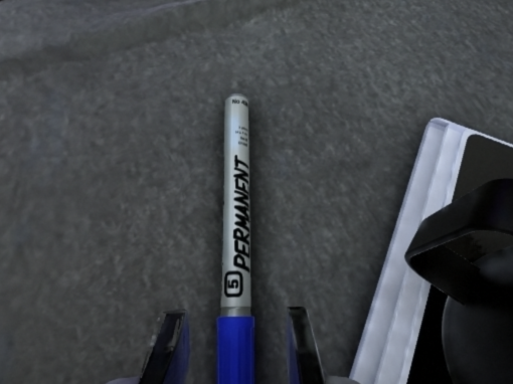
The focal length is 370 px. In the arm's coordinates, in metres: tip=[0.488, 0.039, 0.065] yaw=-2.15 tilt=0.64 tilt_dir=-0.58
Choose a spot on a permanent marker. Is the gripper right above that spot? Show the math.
Permanent marker: pixel (231, 219)
Spot straight below the gripper: (240, 331)
Offset right in the picture ~ -0.005 m
Offset up in the picture ~ 0.048 m
Picture right, in the arm's axes = (cos(yaw), sin(yaw)) = (cos(-2.15), sin(-2.15)) = (-0.547, -0.837)
Picture up, in the arm's axes = (-sin(yaw), cos(yaw)) = (0.837, -0.547)
Move = offset right * picture right + offset up * picture up = -0.005 * (-0.547, -0.837) + 0.048 * (0.837, -0.547) = (0.043, -0.022) m
New position = tip + move = (0.488, 0.039) + (0.043, -0.022) = (0.531, 0.017) m
Distance to move = sqrt(0.043**2 + (-0.022)**2) = 0.048 m
Lined up (within 0.02 m)? 0.048 >= 0.02, so no
